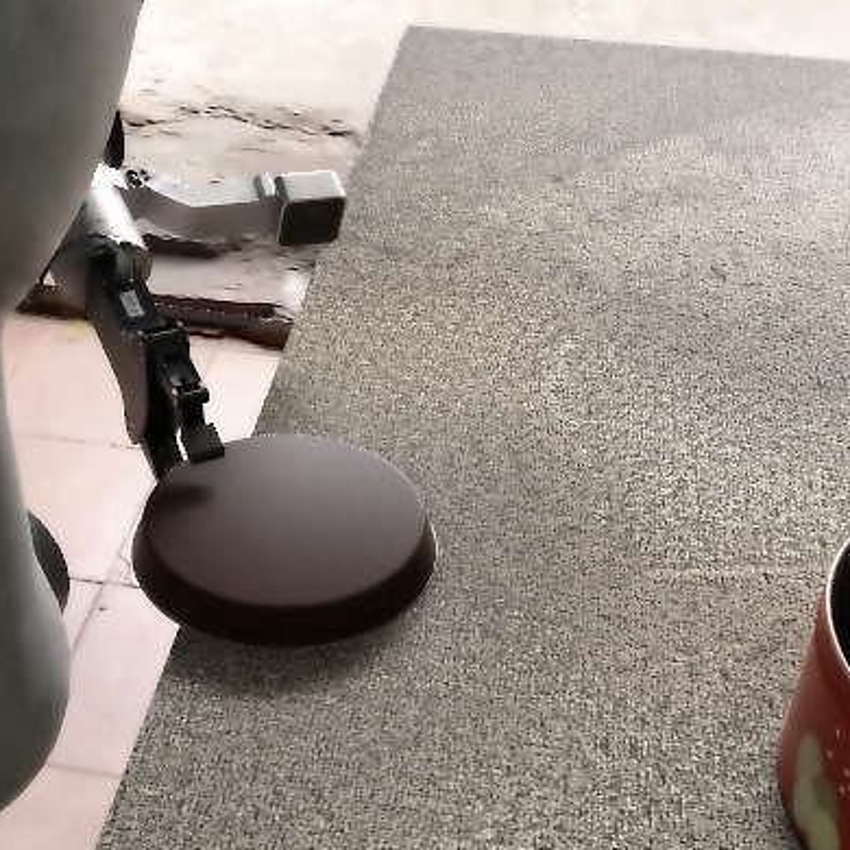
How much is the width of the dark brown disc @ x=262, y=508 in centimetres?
The real-world width of the dark brown disc @ x=262, y=508 is close to 15.2 cm.

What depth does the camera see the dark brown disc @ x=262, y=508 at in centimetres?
From the lens, the dark brown disc @ x=262, y=508 is about 72.9 cm away.

